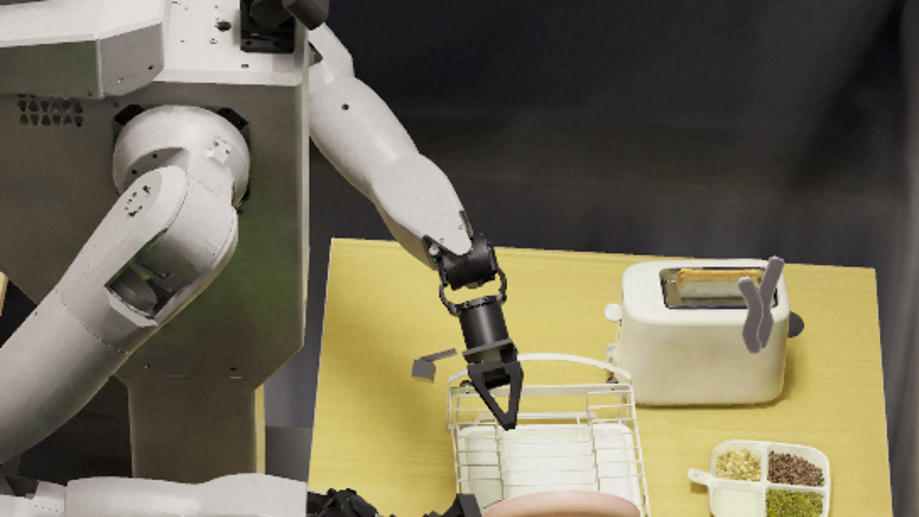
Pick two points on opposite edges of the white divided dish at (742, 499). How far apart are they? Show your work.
Real span ≈ 19.0 cm
Edge pixels: (691, 480), (829, 489)
Span in the image = √((829 - 691)² + (489 - 480)²) = 138 px
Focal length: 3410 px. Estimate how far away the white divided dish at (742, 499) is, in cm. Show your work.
Depth = focal length · real span / span in the image = 3410 · 19.0 / 138 = 469.5 cm
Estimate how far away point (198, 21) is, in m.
3.91
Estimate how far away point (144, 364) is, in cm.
415.8
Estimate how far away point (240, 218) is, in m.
4.00
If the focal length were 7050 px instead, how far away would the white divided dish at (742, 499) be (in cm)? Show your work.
Depth = focal length · real span / span in the image = 7050 · 19.0 / 138 = 970.7 cm
